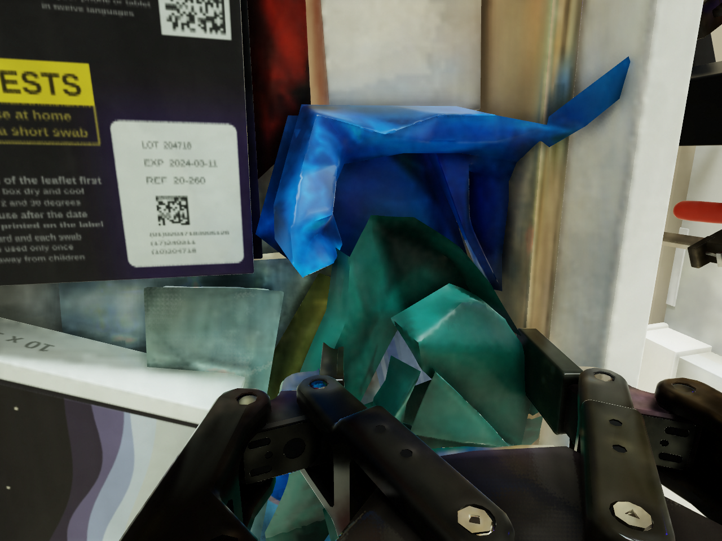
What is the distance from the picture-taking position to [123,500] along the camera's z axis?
169 mm

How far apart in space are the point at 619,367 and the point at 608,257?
4.6cm

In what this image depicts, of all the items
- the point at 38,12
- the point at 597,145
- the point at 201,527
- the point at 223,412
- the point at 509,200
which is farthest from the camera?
the point at 509,200

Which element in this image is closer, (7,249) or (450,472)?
(450,472)

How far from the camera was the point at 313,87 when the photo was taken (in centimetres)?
20.5

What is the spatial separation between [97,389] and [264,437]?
89 mm

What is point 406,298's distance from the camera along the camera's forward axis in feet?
0.537

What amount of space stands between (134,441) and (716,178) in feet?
4.704

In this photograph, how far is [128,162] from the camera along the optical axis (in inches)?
5.61

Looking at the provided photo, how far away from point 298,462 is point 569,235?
0.137 metres

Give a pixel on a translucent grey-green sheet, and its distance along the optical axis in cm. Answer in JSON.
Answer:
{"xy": [202, 320], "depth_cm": 18.1}

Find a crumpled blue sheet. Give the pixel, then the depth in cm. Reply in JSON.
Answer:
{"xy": [412, 143], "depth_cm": 16.8}

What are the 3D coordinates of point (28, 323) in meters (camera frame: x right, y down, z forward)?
(-0.154, 0.024, 0.197)

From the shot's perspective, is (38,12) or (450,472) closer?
(450,472)

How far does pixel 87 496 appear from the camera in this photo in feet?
0.552

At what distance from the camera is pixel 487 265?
0.190 metres

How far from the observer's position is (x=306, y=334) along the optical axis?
0.703 ft

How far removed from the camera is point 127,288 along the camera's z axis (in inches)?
7.60

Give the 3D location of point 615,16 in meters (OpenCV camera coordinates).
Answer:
(0.086, -0.086, 0.145)
